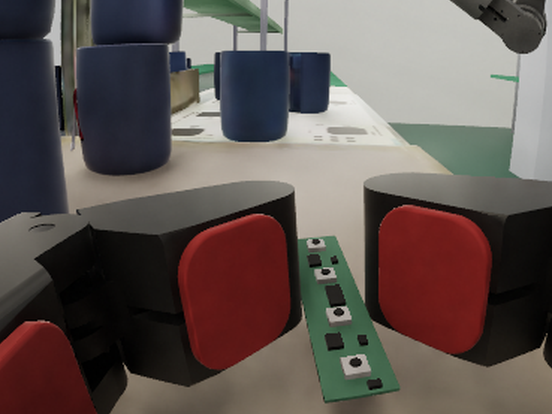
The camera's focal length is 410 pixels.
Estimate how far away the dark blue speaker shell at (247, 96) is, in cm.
51.9
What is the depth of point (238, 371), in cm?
12.6
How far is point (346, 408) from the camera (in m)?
0.110
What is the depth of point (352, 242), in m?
0.229
